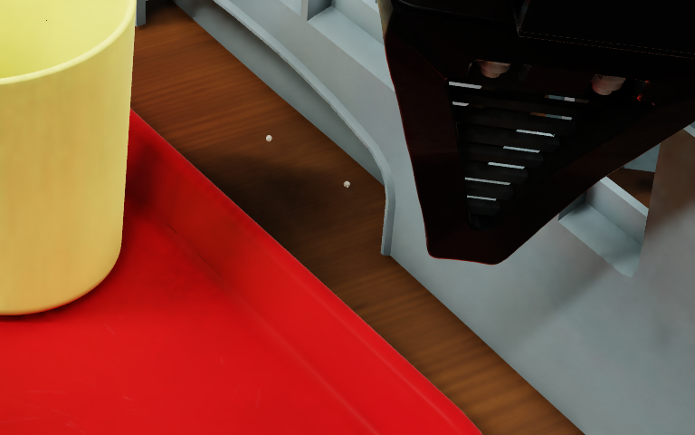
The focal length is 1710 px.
ok so the point at 63,255 and the point at 343,176, which one is further away from the camera in this shot
The point at 343,176

Find the distance between the point at 59,273 and the camera. Round it.
0.46 m

distance from camera to the point at 332,53? Round it.
0.50 m

Give the 3D distance separating the point at 626,81 and the point at 332,53. Round it.
0.19 m

Say how far the point at 343,176 is from the point at 63,255. Round it.
0.11 m

